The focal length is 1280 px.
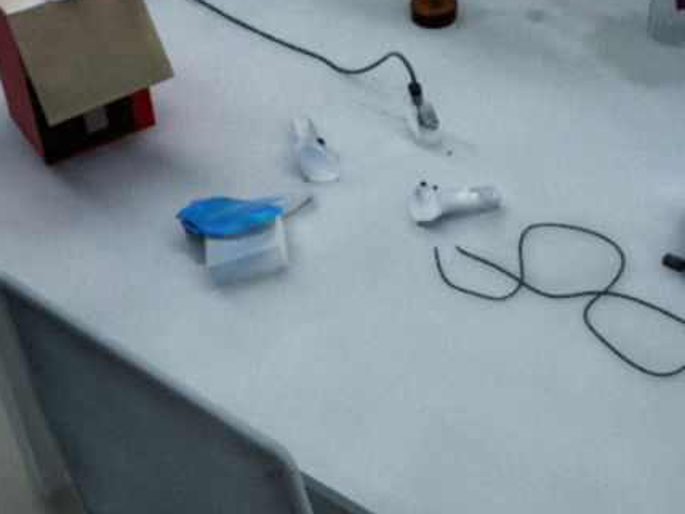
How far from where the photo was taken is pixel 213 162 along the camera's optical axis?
6.243 feet

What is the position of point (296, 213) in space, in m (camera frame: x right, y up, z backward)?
(-0.065, 0.061, -1.807)

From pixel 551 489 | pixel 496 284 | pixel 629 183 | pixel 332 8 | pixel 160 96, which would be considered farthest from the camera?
pixel 332 8

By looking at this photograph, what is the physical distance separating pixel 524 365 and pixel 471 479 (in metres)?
0.186

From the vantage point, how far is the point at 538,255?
171.6cm

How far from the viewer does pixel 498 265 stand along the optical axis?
1707 millimetres

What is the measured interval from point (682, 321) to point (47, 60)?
908 mm

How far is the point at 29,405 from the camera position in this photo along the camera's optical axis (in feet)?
7.353

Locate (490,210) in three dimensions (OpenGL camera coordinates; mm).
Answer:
(207, 65, -1788)

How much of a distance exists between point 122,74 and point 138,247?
241mm

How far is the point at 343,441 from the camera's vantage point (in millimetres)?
1503

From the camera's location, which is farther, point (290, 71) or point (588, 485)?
point (290, 71)

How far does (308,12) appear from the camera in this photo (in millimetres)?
2193

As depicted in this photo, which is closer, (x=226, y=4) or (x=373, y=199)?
(x=373, y=199)

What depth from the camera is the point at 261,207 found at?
68.04 inches

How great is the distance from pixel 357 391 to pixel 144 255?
15.43 inches

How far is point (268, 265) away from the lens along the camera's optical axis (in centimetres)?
170.8
